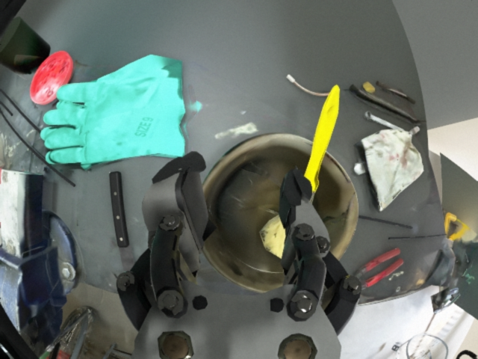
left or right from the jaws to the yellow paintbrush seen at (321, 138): right
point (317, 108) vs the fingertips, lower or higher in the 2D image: higher
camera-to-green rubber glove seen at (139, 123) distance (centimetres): 25.0
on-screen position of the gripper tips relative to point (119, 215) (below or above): above
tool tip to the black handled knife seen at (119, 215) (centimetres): 20.1
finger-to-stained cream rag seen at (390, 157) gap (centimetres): 28.0
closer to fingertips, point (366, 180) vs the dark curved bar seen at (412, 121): point (366, 180)
